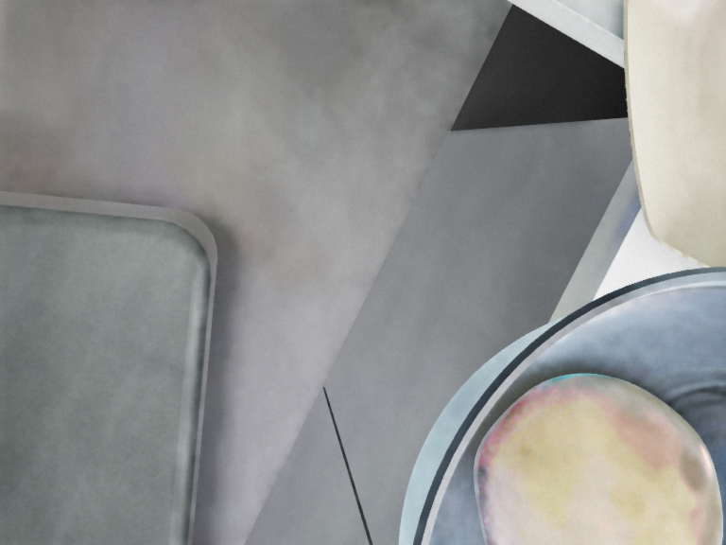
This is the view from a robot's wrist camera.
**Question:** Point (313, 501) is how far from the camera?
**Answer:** around 91 centimeters

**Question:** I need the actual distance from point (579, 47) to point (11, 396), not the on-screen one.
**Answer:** around 68 centimeters

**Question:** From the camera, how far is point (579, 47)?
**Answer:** around 82 centimeters

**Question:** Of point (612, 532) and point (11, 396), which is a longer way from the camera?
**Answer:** point (11, 396)

